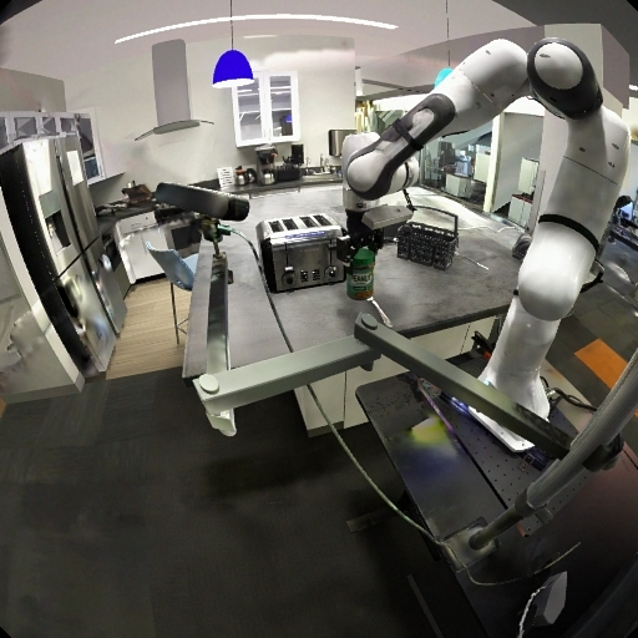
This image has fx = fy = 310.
Question: Distance of the robot desk located at [531, 512] from the lens?
Answer: 25 centimeters.

Question: Say the depth of the stool located at [172, 266].
Answer: 163 centimeters.

Question: Compute the depth of the grey cutlery basket located at [438, 246] in camera coordinates.
Answer: 104 centimeters.

Question: Which of the two, pixel [511, 393] or the peanut butter jar located at [365, 277], is further from the camera?
Answer: The peanut butter jar located at [365, 277].

